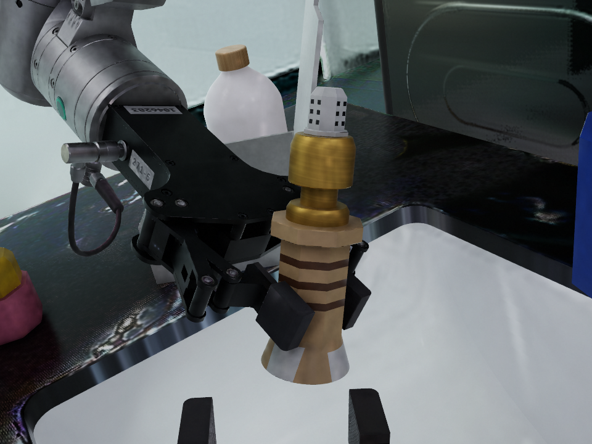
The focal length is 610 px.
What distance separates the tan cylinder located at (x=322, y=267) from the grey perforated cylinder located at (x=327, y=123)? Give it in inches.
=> about 2.0 inches
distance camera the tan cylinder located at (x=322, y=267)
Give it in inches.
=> about 8.8 inches
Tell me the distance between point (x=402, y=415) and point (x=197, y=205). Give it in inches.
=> about 10.6 inches
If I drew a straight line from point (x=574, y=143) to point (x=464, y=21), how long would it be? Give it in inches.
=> about 8.3 inches
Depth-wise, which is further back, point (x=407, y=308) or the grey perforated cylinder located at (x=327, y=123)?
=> point (x=407, y=308)
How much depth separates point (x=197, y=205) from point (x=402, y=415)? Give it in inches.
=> about 7.7 inches
